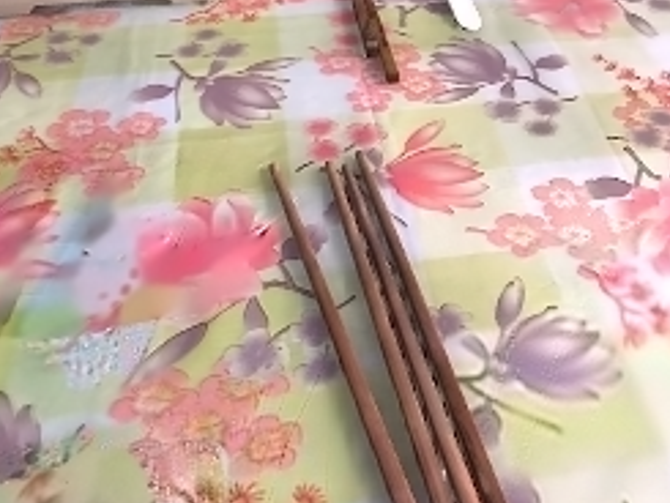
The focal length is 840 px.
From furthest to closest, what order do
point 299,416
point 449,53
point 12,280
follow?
point 449,53
point 12,280
point 299,416

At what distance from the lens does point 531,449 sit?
324 mm

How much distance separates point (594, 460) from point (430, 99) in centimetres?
24.2

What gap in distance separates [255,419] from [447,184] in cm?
16.0

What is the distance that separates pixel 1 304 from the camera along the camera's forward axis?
39.7cm

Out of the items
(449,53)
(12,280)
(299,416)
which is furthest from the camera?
(449,53)

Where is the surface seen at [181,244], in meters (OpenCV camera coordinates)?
(-0.071, -0.004, 0.415)

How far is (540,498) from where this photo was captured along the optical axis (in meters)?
0.310

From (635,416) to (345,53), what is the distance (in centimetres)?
29.6

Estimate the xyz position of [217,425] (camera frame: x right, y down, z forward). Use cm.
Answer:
(-4.4, 6.6, 34.4)

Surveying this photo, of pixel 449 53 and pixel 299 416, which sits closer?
pixel 299 416

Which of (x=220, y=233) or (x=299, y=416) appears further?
(x=220, y=233)

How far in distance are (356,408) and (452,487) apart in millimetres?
50

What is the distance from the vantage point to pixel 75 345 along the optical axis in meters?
0.378

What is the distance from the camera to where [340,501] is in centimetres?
31.7

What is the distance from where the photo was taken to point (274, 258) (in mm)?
405

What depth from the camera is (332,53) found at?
0.526 meters

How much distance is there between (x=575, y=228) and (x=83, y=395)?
23.2 cm

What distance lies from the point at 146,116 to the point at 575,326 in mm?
270

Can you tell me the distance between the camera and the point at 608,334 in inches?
14.10

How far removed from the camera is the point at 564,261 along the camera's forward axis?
1.280 feet

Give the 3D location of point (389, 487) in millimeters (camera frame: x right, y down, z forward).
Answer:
(21, 84, 311)
